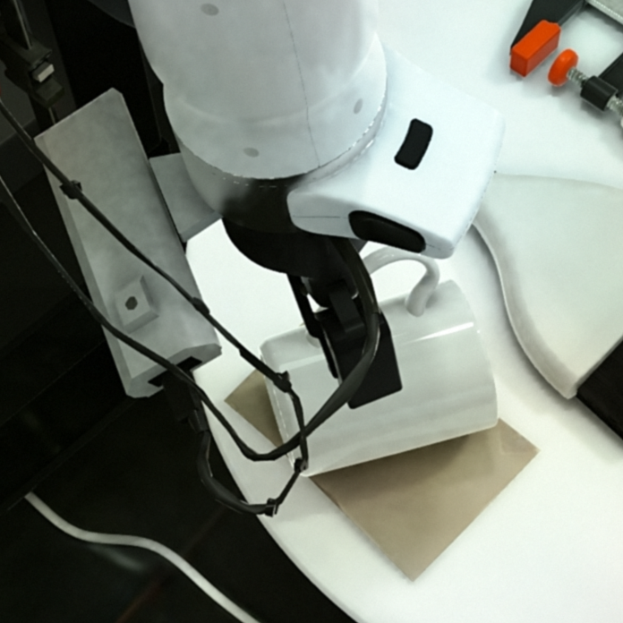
Q: distance camera the surface at (369, 53)
[A] 0.832 metres
[B] 1.228 metres
[C] 1.814 metres
[D] 0.563 metres
A: D
Q: quick check: the surface at (450, 18) or the surface at (453, 111) closer to cam?
[A] the surface at (453, 111)
[B] the surface at (450, 18)
A: A
Q: The surface at (558, 531) and the surface at (103, 540): how much farther off is the second one?
[A] 0.776 metres
[B] 0.427 metres
[C] 1.413 metres
[D] 0.234 metres
A: A
Q: How far back from the lens is the surface at (616, 211)?
[A] 0.483 metres
[B] 0.122 metres
[C] 0.960 metres
[D] 0.243 metres
A: C
